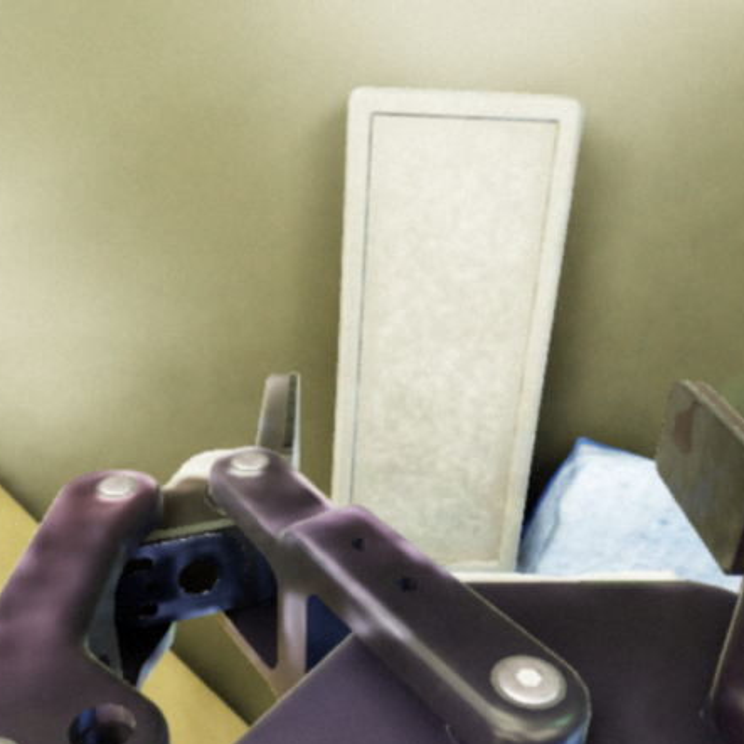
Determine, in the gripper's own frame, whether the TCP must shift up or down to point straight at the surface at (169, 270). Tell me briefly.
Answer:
It's up.
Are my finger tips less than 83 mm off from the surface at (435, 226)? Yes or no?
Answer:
yes
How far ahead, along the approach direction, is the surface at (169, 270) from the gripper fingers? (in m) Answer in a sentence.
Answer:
The remaining forward travel before the fingers are even with the surface at (169, 270) is 0.058 m.
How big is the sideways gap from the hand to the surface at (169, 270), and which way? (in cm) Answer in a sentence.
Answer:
The horizontal offset in the image from the tool tip to the surface at (169, 270) is 7.7 cm to the left.
